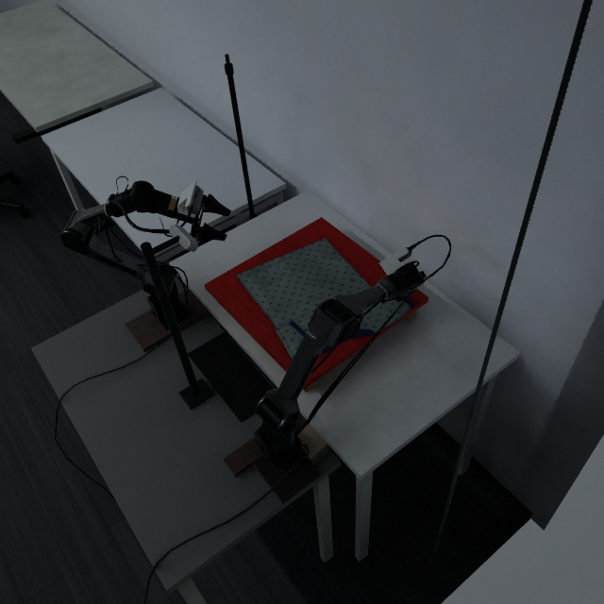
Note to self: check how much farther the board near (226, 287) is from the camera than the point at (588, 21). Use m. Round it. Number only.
0.8
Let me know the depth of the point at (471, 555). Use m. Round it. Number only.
2.1
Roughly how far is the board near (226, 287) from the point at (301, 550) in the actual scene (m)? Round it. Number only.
1.0
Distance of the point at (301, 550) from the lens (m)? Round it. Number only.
2.1
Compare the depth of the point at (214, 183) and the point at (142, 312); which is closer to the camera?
point at (142, 312)
